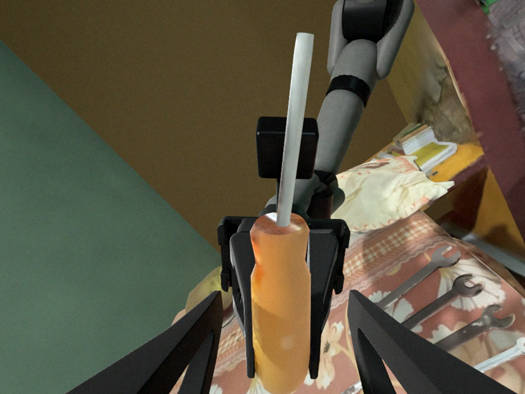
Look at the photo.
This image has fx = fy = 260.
**How far left or right, up or down, and forward or back must the fingertips move to reach the gray wrench at (x=412, y=323) (cm)? A rough figure will do. Spell it out.**
thirteen centimetres to the right; thirteen centimetres down; eleven centimetres forward

**How far ahead, along the approach direction, is the point at (x=253, y=222) from the gripper fingers (cm)? A rough figure will do. Spell it out.**
nine centimetres

**To line the hand up with the silver wrench at (x=498, y=360), how far left or right, and how far up or down (cm)? A rough figure will do. Spell it out.**
seventeen centimetres to the right; eleven centimetres down

**Sideways, where's the point at (x=449, y=336) compared to the fingertips (cm)? A rough figure will do. Spell it out.**
fifteen centimetres to the right

**From the wrist cam's point of view, where is the dark wrench at (x=454, y=342) relative to the gripper's aim, horizontally and vertically (cm)? A rough figure will do. Spell it out.**
fifteen centimetres to the right; twelve centimetres down

